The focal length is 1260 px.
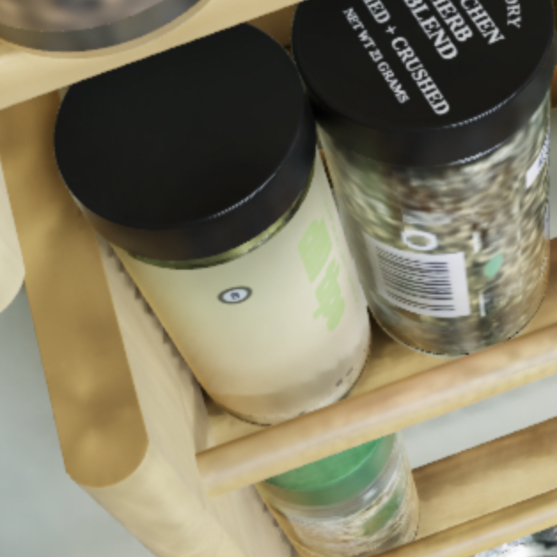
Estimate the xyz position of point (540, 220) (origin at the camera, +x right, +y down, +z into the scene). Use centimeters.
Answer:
(5.6, -1.2, 26.8)

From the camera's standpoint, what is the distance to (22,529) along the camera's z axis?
0.496 m

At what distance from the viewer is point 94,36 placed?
0.530ft

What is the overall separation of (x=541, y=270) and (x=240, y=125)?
3.93 inches

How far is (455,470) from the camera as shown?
1.411 feet

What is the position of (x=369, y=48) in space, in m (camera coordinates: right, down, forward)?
(0.017, -0.042, 0.225)

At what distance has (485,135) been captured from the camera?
0.719 feet

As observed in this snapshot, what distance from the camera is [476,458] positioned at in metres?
0.430

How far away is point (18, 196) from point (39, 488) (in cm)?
24.4

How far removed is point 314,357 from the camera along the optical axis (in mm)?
277

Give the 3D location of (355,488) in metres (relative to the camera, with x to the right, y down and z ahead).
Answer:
(0.020, 0.054, 0.330)

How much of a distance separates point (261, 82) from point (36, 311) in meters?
0.059

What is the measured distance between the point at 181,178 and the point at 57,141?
0.026 meters

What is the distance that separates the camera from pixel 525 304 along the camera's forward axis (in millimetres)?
293

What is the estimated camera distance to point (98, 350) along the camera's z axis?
0.226 meters

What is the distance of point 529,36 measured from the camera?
0.720 ft
